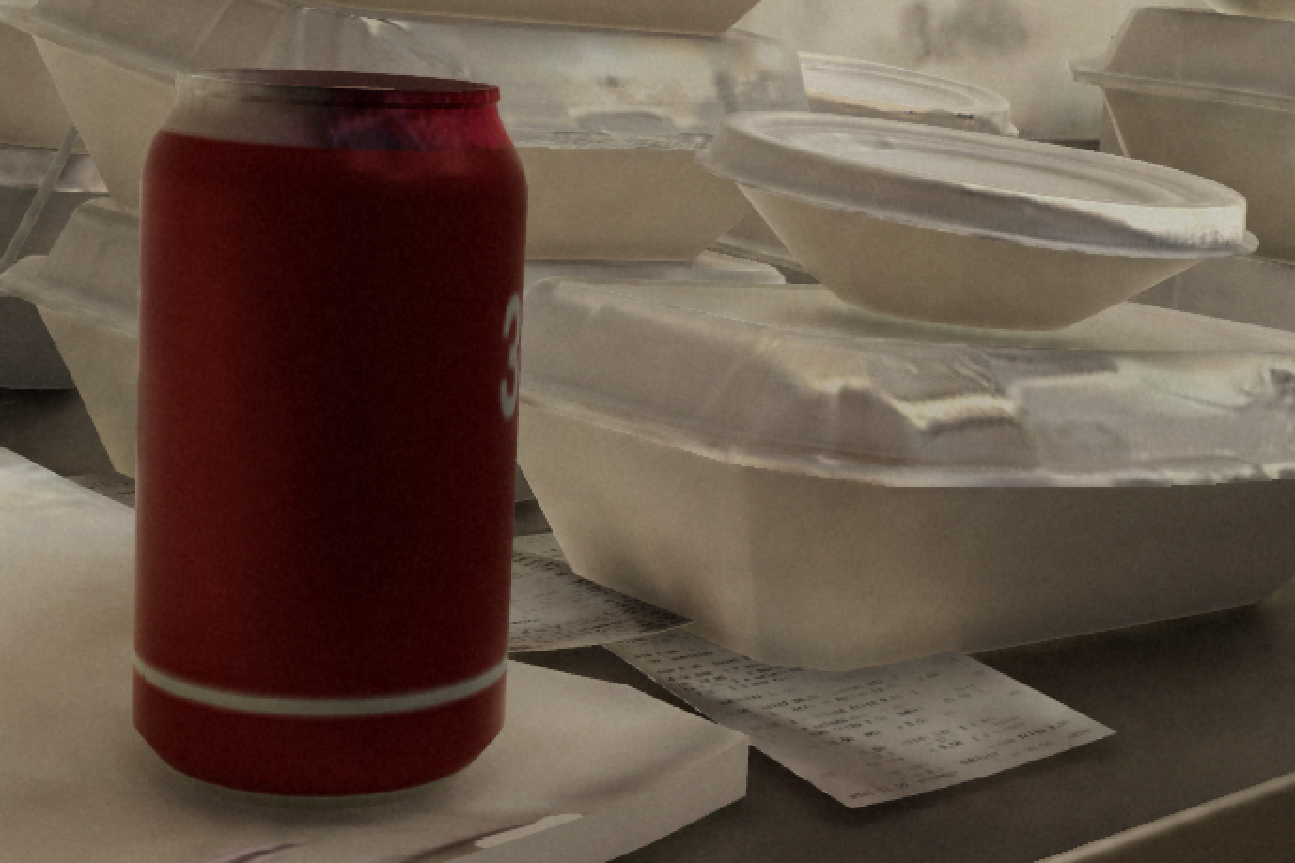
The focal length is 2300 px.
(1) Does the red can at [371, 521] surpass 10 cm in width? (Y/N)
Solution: N
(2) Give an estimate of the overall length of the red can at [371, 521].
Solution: approx. 12.2 cm
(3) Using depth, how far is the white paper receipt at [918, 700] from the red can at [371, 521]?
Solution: approx. 16.3 cm
